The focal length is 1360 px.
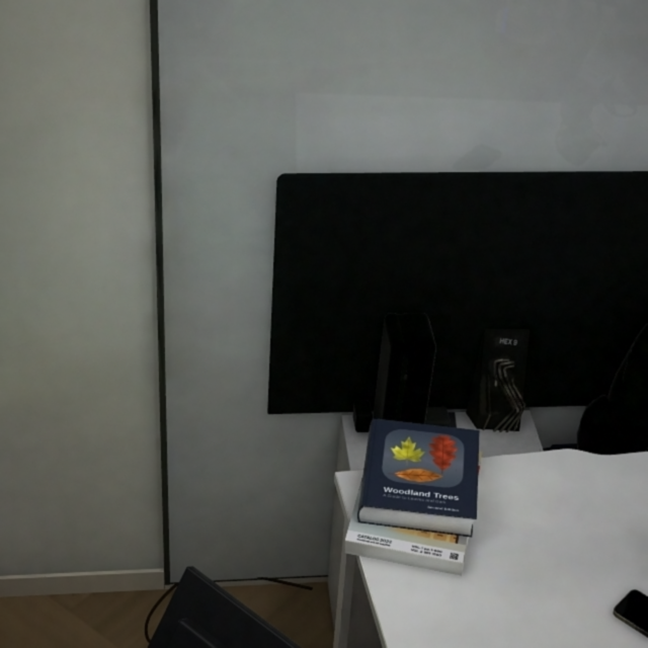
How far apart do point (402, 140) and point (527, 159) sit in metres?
0.25

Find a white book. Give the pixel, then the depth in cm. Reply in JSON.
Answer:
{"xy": [363, 544], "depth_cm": 238.9}

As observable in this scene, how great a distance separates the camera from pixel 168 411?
2920 mm

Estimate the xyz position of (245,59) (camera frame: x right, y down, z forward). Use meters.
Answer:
(-0.141, -0.475, 2.436)

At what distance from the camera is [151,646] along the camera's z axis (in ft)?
5.83

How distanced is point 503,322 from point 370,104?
607 mm

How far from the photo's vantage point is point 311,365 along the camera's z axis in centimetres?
287.8

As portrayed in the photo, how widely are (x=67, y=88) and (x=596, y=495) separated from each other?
4.058 feet

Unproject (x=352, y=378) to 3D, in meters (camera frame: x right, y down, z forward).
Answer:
(0.062, 0.116, 2.913)

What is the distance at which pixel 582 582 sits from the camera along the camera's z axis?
7.827ft

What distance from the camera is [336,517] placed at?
3095 mm

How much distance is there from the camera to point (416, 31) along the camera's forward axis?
8.007ft

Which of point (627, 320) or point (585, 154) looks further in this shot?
point (627, 320)

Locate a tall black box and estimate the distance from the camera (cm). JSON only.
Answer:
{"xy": [398, 387], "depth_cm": 277.2}

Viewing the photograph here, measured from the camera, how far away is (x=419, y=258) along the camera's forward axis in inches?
107.89

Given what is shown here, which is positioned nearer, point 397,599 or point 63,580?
point 397,599

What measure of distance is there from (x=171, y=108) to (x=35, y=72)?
249mm

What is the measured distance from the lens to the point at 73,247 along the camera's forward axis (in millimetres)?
2655

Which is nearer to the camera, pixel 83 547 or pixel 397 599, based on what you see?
pixel 397 599
